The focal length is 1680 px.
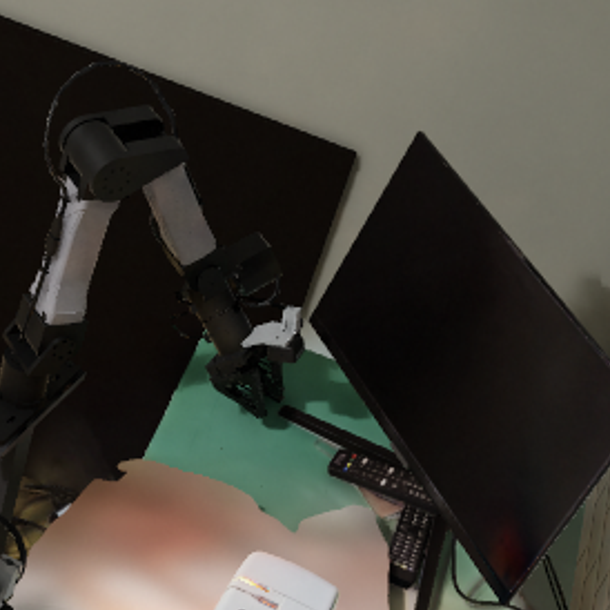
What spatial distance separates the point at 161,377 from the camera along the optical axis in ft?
9.740

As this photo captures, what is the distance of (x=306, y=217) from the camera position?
2725mm

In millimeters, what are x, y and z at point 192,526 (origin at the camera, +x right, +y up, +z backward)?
(-141, -278, -2101)

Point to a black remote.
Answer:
[404,484]

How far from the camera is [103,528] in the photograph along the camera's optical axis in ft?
6.796

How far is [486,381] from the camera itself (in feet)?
6.831

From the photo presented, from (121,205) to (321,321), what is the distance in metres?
0.581

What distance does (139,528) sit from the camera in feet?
6.826

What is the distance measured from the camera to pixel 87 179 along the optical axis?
1.986 metres

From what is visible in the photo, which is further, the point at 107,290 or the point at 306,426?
the point at 107,290

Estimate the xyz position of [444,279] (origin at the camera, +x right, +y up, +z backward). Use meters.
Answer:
(0.179, 0.033, -2.160)

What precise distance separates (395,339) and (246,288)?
21.4 centimetres

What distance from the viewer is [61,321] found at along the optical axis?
2.119 metres

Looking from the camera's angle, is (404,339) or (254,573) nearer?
(254,573)

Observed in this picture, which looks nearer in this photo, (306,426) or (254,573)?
(254,573)

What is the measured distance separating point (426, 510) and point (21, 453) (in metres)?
0.551

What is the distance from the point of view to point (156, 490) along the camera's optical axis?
7.049ft

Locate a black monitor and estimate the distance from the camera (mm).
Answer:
[510,384], 2048 mm

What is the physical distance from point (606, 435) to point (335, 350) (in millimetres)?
511
